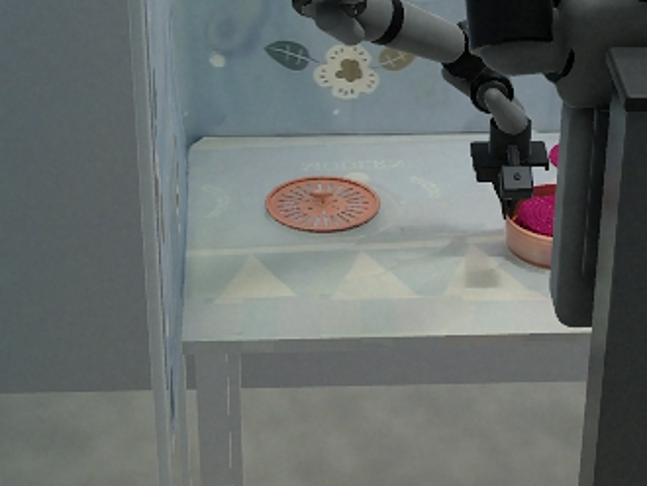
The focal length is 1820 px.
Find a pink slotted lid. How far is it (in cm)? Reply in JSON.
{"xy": [318, 208], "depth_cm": 259.7}
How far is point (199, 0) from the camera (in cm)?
265.5
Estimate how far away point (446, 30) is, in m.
2.304
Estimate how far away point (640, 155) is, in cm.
188.3
